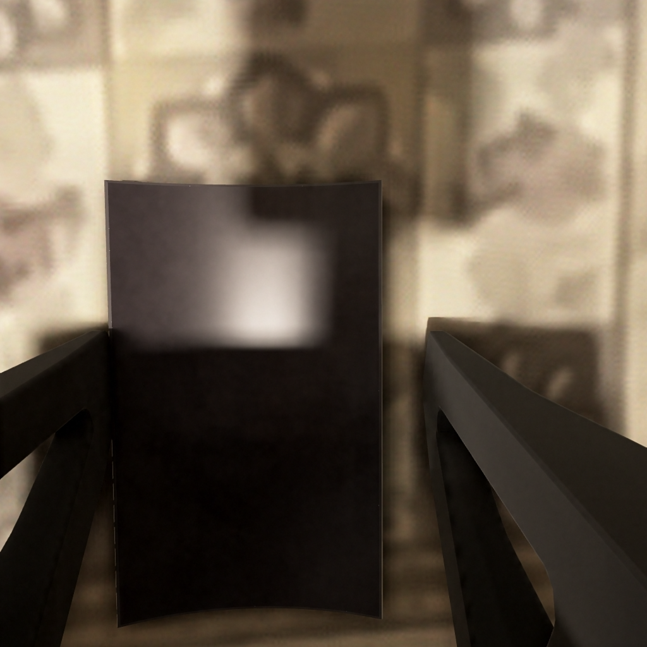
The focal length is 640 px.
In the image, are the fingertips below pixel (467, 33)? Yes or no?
Yes.
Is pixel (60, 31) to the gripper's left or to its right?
That's left.
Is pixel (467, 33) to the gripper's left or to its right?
That's right.
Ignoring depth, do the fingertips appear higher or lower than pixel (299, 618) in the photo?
The fingertips are higher in the photo.
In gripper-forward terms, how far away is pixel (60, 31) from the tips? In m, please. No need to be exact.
Still 0.03 m.
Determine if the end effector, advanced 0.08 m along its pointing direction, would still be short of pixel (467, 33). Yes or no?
No
